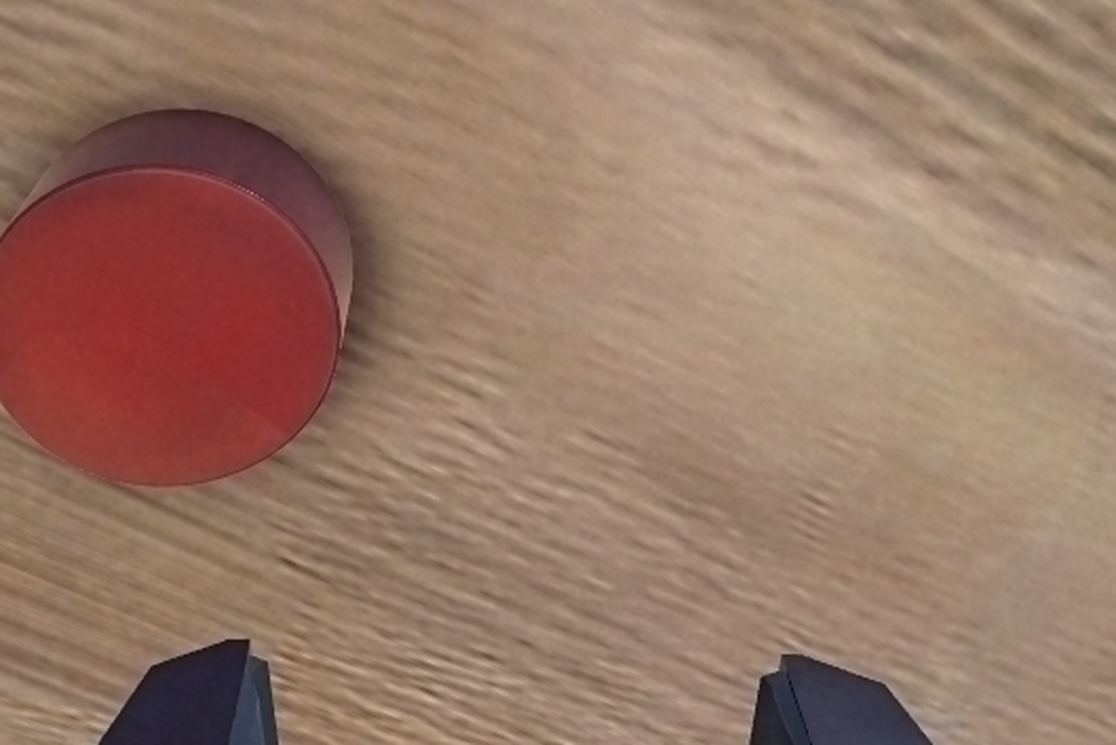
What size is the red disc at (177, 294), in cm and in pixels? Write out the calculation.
True size ~ 4.4 cm
Edges: (66, 462), (281, 139)
Apparent size = sqrt((281 - 66)**2 + (462 - 139)**2) = 388 px
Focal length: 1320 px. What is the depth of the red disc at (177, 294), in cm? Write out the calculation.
Depth = focal length * true size / apparent size = 1320 * 4.4 / 388 = 15.0 cm
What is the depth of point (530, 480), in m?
0.172
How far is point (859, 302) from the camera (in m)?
0.156
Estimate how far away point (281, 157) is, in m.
0.141
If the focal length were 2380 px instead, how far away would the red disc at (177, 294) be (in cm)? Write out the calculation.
Depth = focal length * true size / apparent size = 2380 * 4.4 / 388 = 27.0 cm
